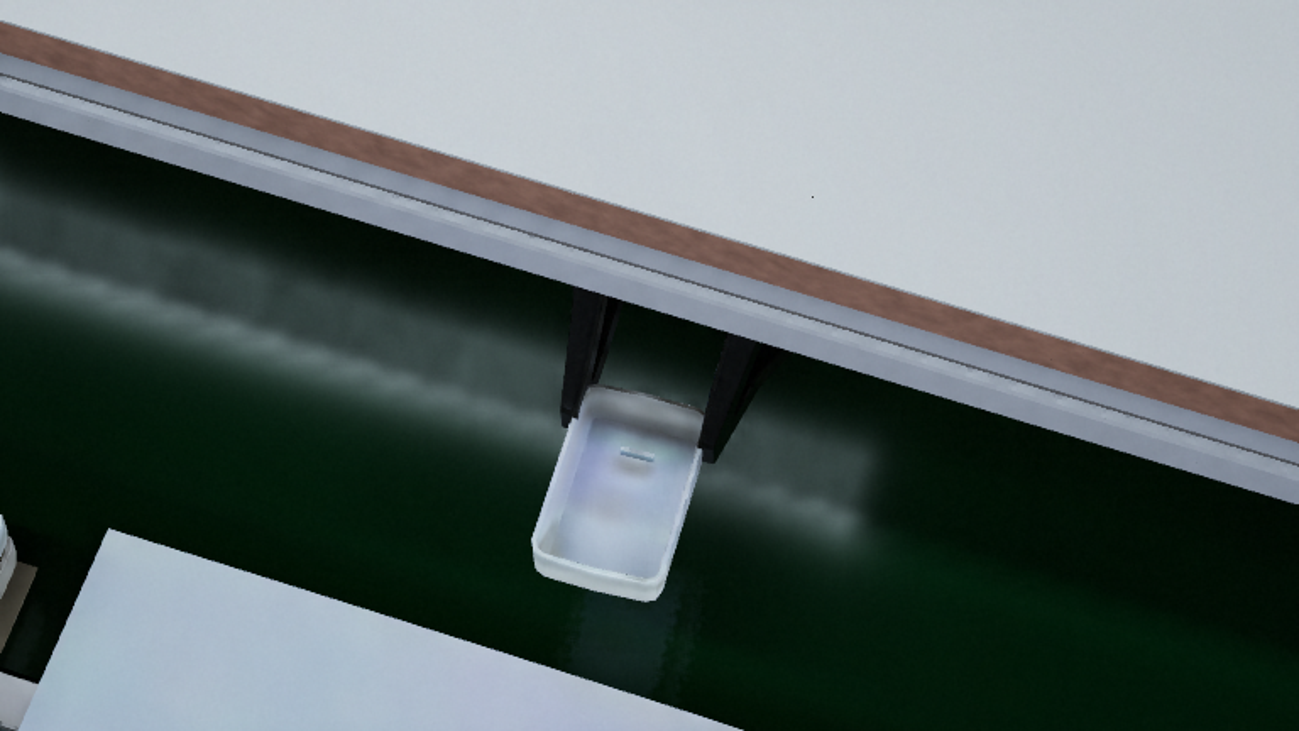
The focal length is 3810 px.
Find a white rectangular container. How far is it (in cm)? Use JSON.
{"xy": [624, 508], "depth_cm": 110.5}
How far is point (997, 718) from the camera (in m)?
1.134
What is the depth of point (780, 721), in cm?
113.3
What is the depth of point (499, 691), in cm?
113.0
